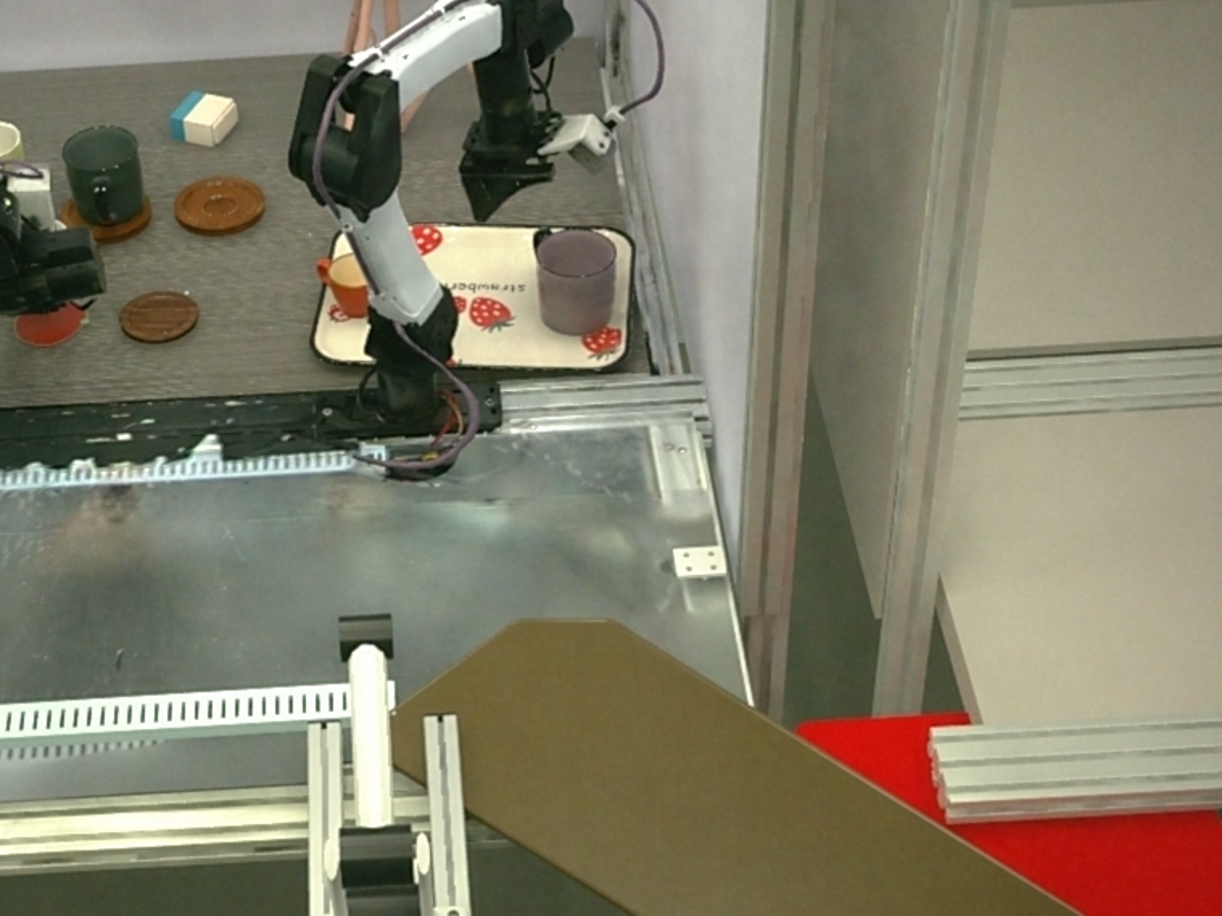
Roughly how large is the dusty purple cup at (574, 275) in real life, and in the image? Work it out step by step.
Physical size ≈ 12.0 cm
Opposite edges: (574, 229), (574, 336)
Apparent size = 336 - 229 = 107 px
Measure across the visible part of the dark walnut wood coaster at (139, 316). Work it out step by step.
Physical size ≈ 9.1 cm
Opposite edges: (119, 317), (199, 317)
Apparent size = 199 - 119 = 80 px
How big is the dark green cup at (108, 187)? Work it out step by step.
Physical size ≈ 12.1 cm
Opposite edges: (94, 127), (117, 225)
Apparent size = sqrt((117 - 94)^2 + (225 - 127)^2) = 101 px
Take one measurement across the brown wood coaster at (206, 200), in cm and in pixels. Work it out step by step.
Physical size ≈ 11.0 cm
Opposite edges: (174, 206), (265, 206)
Apparent size = 265 - 174 = 91 px
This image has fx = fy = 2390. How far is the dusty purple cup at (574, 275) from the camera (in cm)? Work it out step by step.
Distance = focal length * physical size / apparent size = 2390 * 12.0 / 107 = 268.0 cm
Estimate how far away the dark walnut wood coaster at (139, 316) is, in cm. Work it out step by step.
Distance = focal length * physical size / apparent size = 2390 * 9.1 / 80 = 271.9 cm
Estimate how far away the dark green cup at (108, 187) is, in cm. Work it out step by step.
Distance = focal length * physical size / apparent size = 2390 * 12.1 / 101 = 286.3 cm
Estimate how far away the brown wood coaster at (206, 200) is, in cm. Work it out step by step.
Distance = focal length * physical size / apparent size = 2390 * 11.0 / 91 = 288.9 cm
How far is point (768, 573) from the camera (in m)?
2.312
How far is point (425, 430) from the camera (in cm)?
252.9
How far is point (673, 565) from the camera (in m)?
2.357
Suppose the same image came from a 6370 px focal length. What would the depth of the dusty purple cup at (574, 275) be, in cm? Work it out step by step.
Distance = focal length * physical size / apparent size = 6370 * 12.0 / 107 = 714.4 cm
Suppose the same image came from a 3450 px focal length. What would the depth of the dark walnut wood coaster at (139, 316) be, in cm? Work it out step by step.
Distance = focal length * physical size / apparent size = 3450 * 9.1 / 80 = 392.4 cm
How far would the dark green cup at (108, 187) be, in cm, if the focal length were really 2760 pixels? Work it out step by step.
Distance = focal length * physical size / apparent size = 2760 * 12.1 / 101 = 330.7 cm
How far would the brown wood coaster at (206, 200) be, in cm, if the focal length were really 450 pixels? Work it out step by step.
Distance = focal length * physical size / apparent size = 450 * 11.0 / 91 = 54.4 cm
